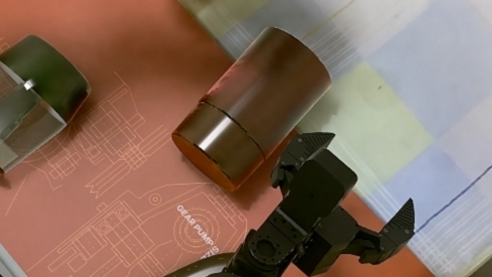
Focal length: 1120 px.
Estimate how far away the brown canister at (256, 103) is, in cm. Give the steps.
Actual size ≈ 19.8 cm
Opposite edges: (197, 168), (308, 47)
Size in the image = √((308 - 197)² + (168 - 47)²) = 164 px
Depth = focal length × actual size / size in the image = 1120 × 19.8 / 164 = 135.2 cm
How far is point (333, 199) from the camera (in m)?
1.037
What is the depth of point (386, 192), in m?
1.402
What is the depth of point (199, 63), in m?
1.437
